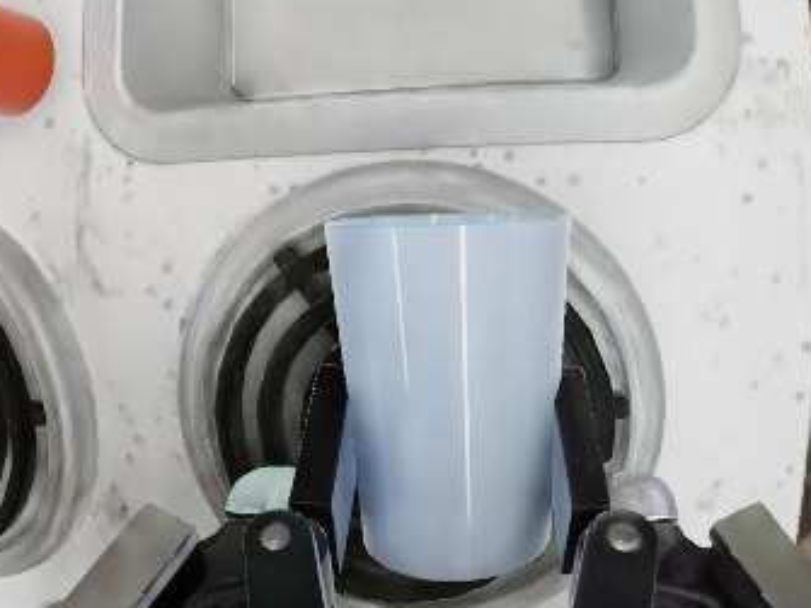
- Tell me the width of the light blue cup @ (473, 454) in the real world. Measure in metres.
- 0.038 metres
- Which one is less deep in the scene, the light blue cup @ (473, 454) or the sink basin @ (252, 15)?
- The light blue cup
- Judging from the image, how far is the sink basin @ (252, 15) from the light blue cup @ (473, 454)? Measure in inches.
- 7.7 inches
